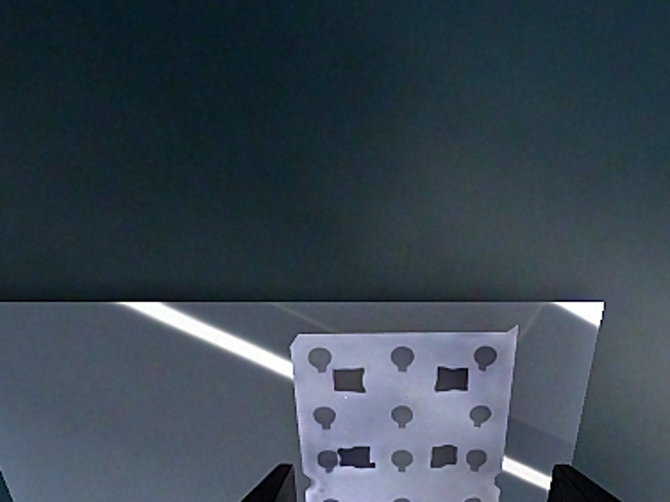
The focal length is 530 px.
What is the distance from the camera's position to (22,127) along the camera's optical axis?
0.098 metres

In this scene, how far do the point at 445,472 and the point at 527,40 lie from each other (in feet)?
0.281

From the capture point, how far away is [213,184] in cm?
9.8

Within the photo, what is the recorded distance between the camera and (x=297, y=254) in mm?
101

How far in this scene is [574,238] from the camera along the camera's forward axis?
95mm

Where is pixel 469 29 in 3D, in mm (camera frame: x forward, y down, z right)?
(86, -34, 22)

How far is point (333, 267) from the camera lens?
10.1cm

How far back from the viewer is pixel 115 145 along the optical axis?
97 mm

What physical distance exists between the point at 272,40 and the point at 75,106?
0.035 m

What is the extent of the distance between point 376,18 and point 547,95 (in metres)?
0.030

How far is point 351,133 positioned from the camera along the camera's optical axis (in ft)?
0.305

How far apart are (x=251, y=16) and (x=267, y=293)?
0.154ft

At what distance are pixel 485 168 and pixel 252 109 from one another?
41 mm

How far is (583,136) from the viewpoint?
8.9cm

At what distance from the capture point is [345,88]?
91 mm

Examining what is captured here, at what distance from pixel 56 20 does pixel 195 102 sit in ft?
0.076

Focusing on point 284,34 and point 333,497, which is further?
point 333,497

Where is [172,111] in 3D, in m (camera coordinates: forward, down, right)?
(0.095, -0.023, -0.026)

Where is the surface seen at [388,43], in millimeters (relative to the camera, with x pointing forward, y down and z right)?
(88, -32, 9)

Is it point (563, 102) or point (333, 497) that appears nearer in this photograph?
point (563, 102)
